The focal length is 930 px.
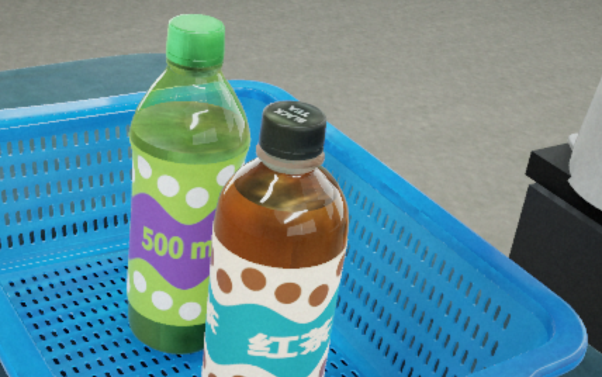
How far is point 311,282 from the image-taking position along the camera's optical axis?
1.417 feet

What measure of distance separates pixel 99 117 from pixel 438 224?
24.2 centimetres

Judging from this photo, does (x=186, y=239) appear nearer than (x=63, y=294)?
Yes

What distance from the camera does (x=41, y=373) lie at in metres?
0.389

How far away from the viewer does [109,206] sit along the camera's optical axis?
0.649m

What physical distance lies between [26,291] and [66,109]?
0.123m

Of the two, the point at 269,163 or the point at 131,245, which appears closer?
the point at 269,163

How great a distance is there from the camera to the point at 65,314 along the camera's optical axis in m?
0.583

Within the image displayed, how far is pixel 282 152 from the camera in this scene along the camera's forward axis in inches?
16.31

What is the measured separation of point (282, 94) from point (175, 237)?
0.623 feet

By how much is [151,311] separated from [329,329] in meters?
0.126

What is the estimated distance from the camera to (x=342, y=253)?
1.451ft

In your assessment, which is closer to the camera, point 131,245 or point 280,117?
point 280,117

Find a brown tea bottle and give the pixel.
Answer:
(273, 238)

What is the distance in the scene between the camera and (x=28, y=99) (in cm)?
85.0

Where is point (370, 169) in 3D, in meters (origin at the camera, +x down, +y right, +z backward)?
(-0.012, 0.043, -0.583)

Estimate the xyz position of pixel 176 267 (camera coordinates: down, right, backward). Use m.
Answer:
(0.045, -0.070, -0.523)

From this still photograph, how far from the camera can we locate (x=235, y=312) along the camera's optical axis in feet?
1.453
